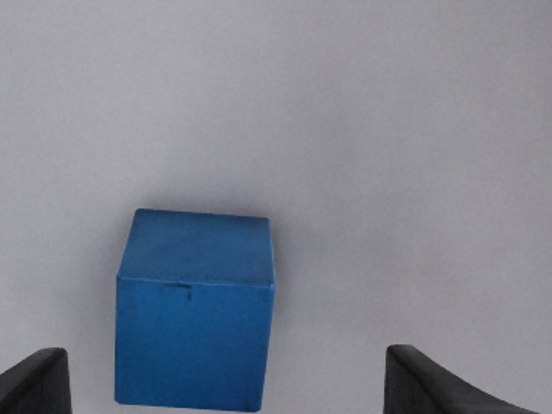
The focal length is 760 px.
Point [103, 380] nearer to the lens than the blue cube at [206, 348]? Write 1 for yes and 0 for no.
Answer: 0
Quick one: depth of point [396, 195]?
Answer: It's roughly 27.5 cm from the lens.
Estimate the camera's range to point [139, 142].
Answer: I'd say 26.3 cm.
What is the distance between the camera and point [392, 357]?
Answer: That's 17.3 cm.
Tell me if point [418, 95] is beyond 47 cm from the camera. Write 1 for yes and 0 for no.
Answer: 0
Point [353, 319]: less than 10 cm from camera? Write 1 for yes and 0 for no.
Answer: 0
